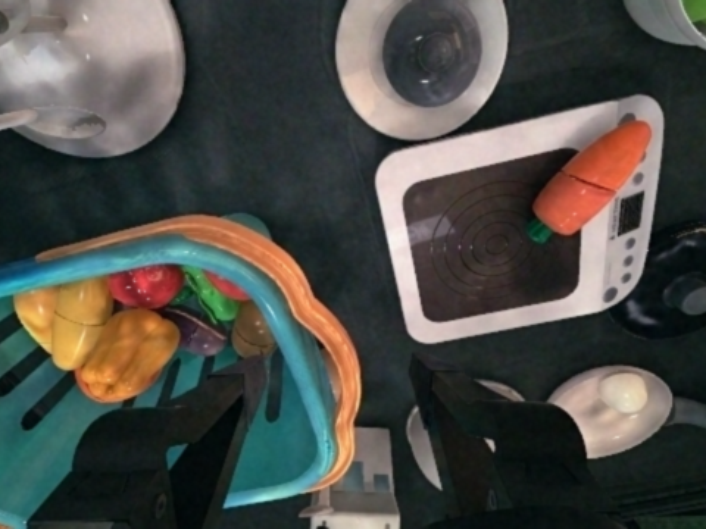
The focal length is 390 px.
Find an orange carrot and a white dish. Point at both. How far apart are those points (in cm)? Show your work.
Orange carrot: pixel (569, 191), depth ≈ 22.0 cm
White dish: pixel (419, 121), depth ≈ 25.3 cm
Gap across the image ≈ 9.4 cm
Depth gap = 25.3 - 22.0 = 3.3 cm
Straight-line distance = √(gap across the image² + depth gap²) = √(9.4² + 3.3²) = 10.0 cm
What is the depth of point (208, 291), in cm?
28.6
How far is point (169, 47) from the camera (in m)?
0.229
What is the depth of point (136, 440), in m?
0.090
